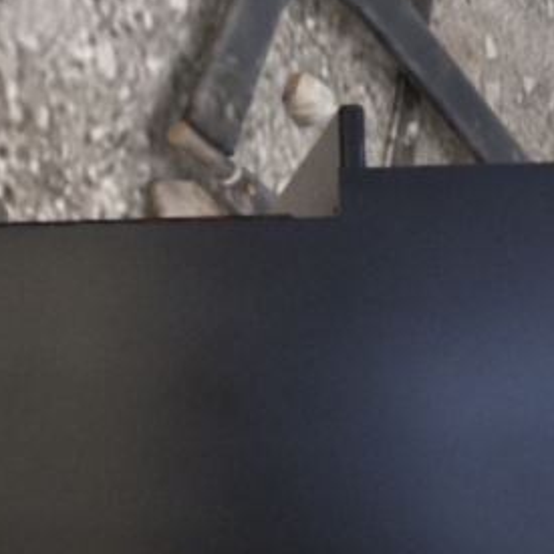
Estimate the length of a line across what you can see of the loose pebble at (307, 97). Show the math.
Actual size ≈ 1.7 cm
Endpoints: (295, 72), (320, 122)
Apparent size = √((320 - 295)² + (122 - 72)²) = 56 px
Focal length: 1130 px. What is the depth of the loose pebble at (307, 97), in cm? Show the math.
Depth = focal length · actual size / apparent size = 1130 · 1.7 / 56 = 34.3 cm
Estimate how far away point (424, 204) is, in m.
0.06
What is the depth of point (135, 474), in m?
0.06
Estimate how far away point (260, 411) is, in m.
0.06
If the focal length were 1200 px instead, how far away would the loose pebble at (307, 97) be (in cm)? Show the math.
Depth = focal length · actual size / apparent size = 1200 · 1.7 / 56 = 36.4 cm
